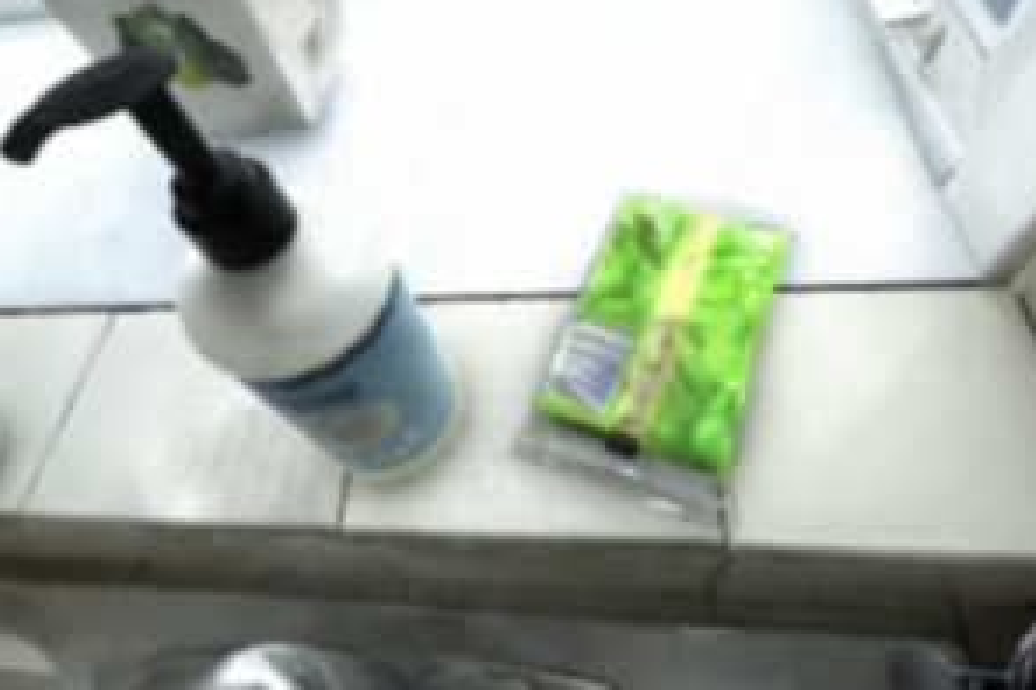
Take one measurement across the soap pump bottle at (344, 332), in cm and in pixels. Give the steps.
Physical size ≈ 5.5 cm
Edges: (254, 391), (409, 290)
Size in pixels = √((409 − 254)² + (391 − 290)²) = 185 px
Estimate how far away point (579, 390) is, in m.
0.25
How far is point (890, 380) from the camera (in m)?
0.25
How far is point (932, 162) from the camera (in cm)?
29.4
